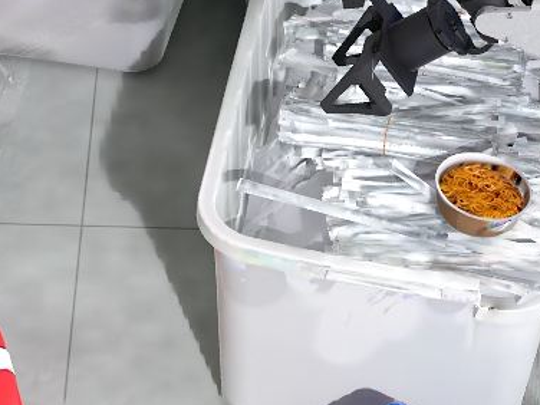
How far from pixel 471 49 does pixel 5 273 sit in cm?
122.6

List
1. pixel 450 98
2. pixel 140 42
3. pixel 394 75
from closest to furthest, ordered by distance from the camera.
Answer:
pixel 394 75, pixel 450 98, pixel 140 42

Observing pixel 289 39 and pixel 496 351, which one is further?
pixel 289 39

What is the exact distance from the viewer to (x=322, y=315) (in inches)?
110.38

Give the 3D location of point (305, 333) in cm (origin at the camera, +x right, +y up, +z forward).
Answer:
(4.9, -18.4, 284.7)

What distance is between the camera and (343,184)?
274.5 cm

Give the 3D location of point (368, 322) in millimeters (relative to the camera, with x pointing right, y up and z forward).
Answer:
(135, -165, 2794)

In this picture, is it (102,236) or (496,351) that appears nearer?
(496,351)

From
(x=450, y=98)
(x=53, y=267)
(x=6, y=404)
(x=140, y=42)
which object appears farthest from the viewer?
(x=140, y=42)

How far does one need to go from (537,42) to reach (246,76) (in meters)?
0.84

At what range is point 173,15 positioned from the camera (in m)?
3.55

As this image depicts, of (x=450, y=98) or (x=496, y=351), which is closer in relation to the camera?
(x=496, y=351)

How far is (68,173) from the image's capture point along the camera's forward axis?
3.38 m

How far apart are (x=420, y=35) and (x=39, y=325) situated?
3.754 feet

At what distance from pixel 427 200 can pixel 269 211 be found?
31.5 cm

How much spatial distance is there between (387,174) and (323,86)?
10.75 inches

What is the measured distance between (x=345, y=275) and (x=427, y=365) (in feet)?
0.80

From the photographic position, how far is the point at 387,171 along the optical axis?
2.77 m

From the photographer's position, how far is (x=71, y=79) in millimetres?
3527

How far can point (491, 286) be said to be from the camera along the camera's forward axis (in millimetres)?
2684

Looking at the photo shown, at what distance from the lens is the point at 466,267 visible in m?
2.69

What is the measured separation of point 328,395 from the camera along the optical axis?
295.0cm

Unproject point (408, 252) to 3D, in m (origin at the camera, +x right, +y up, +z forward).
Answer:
(0.184, -0.066, 2.700)
